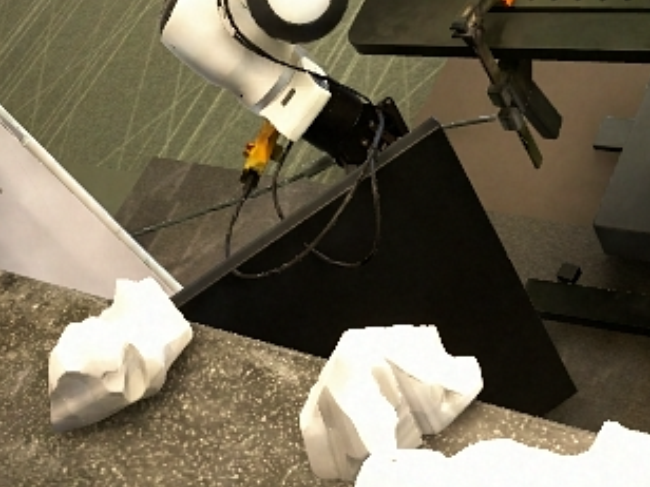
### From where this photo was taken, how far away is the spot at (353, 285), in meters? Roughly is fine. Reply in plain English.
Estimated at 1.2 m.

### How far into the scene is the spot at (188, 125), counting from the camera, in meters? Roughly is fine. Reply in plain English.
2.4 m from the camera.

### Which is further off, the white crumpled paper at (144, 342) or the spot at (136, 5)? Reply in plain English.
The spot at (136, 5).

